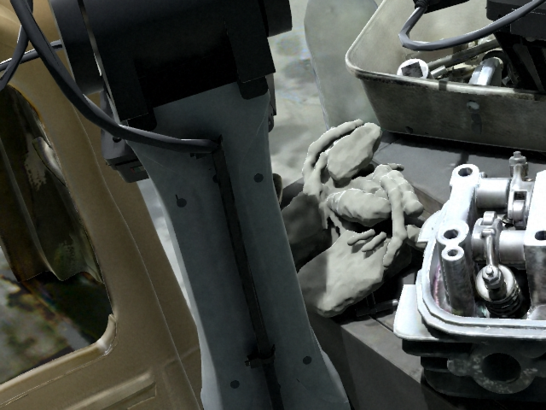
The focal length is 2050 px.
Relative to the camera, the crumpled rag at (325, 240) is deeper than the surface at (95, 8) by 0.49 m.
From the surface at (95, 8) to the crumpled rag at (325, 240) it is 0.51 m.
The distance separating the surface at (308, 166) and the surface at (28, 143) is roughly 0.52 m.
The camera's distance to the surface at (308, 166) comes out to 1.30 m.
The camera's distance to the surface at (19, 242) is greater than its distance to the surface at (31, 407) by 0.36 m.
